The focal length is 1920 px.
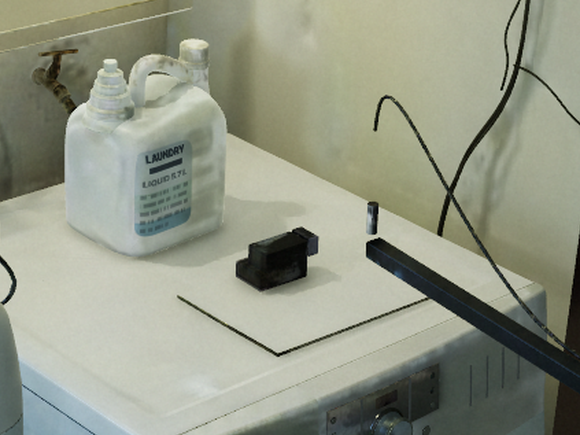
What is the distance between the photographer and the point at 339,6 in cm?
295.3

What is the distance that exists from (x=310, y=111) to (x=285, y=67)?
3.25 inches

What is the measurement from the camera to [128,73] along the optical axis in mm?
3240

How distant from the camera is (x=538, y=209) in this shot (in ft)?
9.076

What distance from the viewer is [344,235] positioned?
2.753 meters

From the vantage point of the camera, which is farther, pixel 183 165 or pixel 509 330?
pixel 183 165

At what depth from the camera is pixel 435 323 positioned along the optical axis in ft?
8.279

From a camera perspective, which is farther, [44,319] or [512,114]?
[512,114]

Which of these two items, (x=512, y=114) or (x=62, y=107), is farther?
(x=62, y=107)

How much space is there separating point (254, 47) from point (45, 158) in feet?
1.285

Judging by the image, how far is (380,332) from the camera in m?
2.492

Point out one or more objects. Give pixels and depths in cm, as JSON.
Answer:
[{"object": "large white jug", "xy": [163, 196], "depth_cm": 263.6}, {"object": "small black block", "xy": [277, 257], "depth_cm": 257.6}]

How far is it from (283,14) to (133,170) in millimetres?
559

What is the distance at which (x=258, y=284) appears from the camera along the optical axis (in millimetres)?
2577

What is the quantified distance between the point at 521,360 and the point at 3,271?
713 mm

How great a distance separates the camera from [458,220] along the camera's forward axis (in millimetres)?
2888

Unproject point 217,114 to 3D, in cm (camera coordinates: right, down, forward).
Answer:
(-10.1, -14.3, 267.0)

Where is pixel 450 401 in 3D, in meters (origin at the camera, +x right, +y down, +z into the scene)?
(0.210, 0.241, 2.508)
